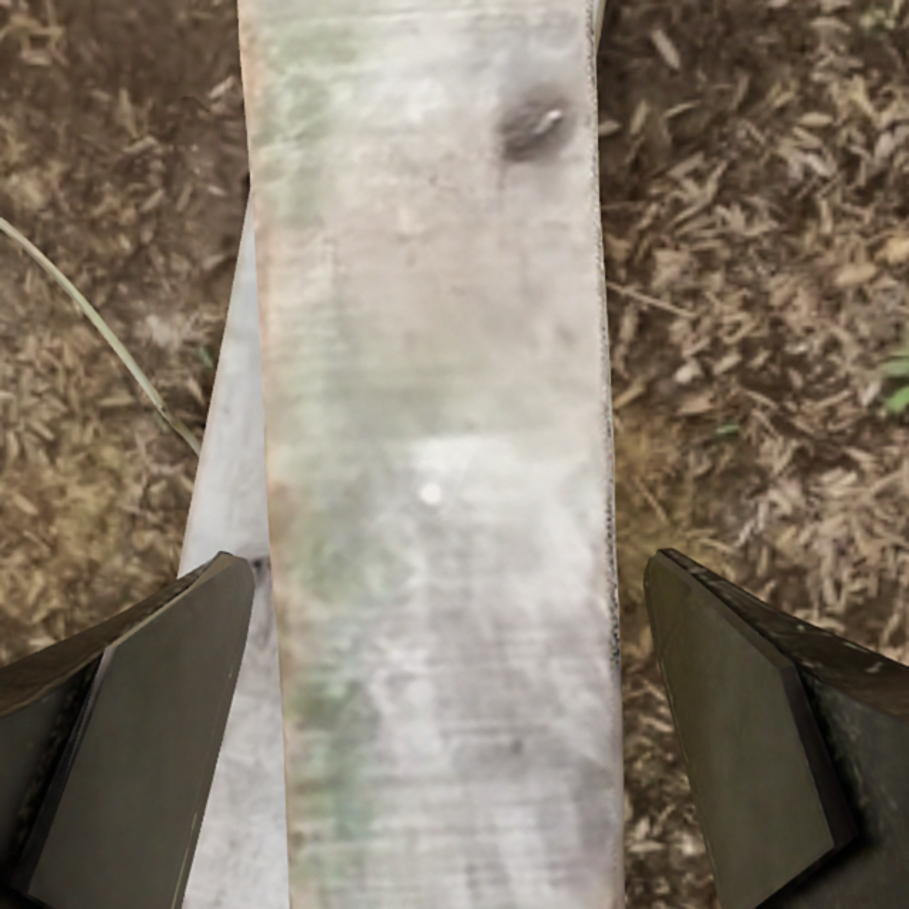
Relative to the jaws, the side-to-side position of the thin curved stem seen at (115, 341) is 8.9 centimetres to the left.
From the fingertips, the nearer of point (165, 213) and point (203, 482) is point (203, 482).
The thin curved stem seen at (115, 341) lies ahead of the gripper tips, along the gripper axis, by 7.0 centimetres.
I need to move sideways to line up with point (527, 27), and the move is 1.6 centimetres to the right.
